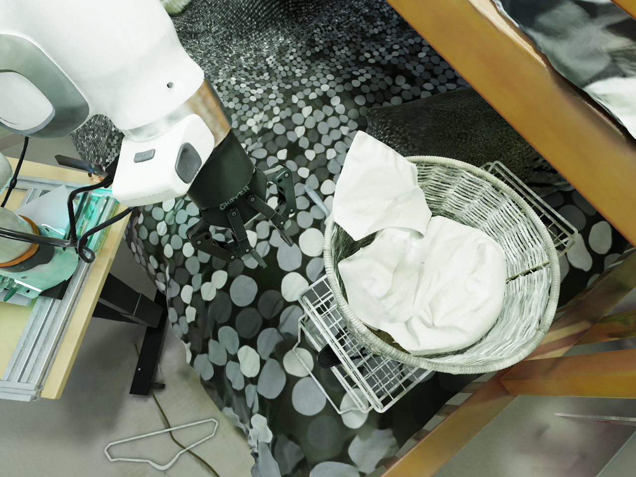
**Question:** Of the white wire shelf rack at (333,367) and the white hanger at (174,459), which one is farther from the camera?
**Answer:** white hanger

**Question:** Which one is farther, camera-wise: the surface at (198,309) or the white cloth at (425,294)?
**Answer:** surface at (198,309)

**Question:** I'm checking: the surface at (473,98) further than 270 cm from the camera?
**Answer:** No

